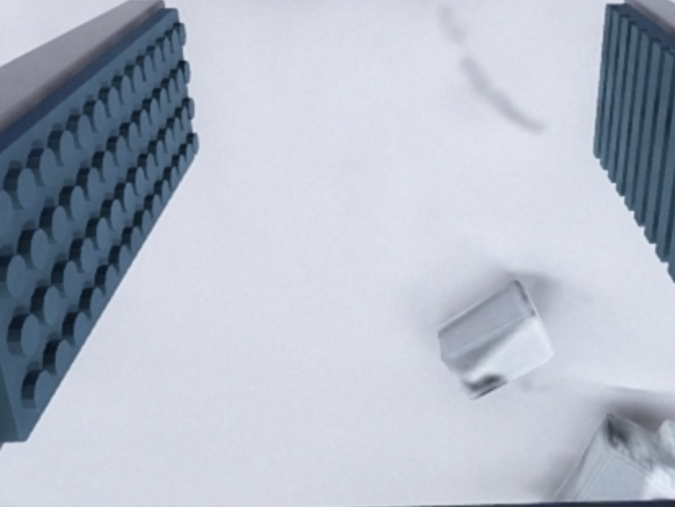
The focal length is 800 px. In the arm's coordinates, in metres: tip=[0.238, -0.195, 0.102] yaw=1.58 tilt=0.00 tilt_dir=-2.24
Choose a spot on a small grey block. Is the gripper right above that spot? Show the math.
Small grey block: pixel (514, 350)
Where the gripper would land: (395, 18)
Gap right in the picture ~ 0.023 m
Gap up in the picture ~ -0.065 m
Picture right, in the arm's axes = (cos(yaw), sin(yaw)) = (cos(1.58), sin(1.58)) = (-0.009, 1.000)
Picture up, in the arm's axes = (-sin(yaw), cos(yaw)) = (-1.000, -0.009)
Move = gap right * picture right + gap up * picture up = 0.023 * (-0.009, 1.000) + (-0.065) * (-1.000, -0.009) = (0.065, 0.024) m
Goal = tip + move = (0.238, -0.195) + (0.065, 0.024) = (0.303, -0.171) m
Length of the move = sqrt(0.065**2 + 0.024**2) = 0.069 m
Lined up (within 0.02 m)? 0.069 >= 0.02, so no
